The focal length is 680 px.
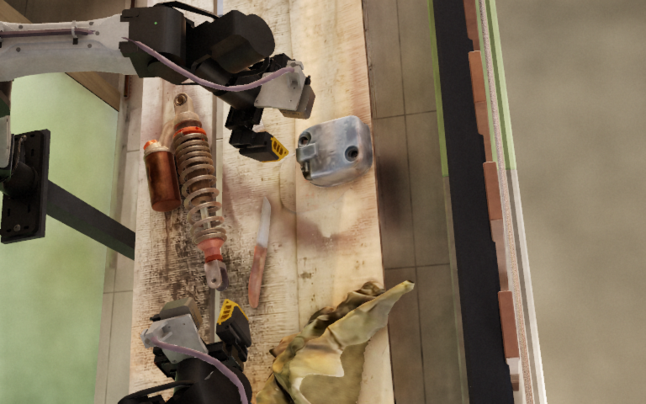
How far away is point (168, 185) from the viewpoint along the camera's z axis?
1132 millimetres

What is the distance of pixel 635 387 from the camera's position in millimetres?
1638

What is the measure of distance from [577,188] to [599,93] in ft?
0.949

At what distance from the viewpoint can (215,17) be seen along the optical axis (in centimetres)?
87.9

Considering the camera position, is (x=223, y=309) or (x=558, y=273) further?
(x=558, y=273)

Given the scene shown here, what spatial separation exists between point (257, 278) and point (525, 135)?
1.112 metres

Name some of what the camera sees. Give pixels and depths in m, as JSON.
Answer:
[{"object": "grey shock absorber", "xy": [176, 133], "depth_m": 1.150}, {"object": "brown handled knife", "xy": [255, 272], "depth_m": 1.080}, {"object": "olive green rag", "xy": [323, 375], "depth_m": 0.927}, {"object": "grey metal cover", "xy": [335, 160], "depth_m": 1.040}]

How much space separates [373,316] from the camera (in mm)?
959

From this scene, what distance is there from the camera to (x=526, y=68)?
6.484 feet

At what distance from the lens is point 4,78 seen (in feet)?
2.811

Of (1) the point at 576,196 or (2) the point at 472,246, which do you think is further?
(1) the point at 576,196

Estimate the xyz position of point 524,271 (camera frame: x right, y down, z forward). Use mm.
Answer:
(383, 132, 1302)

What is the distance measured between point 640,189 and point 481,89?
4.700ft

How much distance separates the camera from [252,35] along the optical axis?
84.9 cm

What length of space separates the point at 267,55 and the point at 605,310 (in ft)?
4.058

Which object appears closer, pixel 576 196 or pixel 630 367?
pixel 630 367

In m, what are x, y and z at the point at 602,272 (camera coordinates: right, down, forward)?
(0.712, 0.179, 1.742)

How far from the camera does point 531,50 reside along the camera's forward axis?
6.538 ft
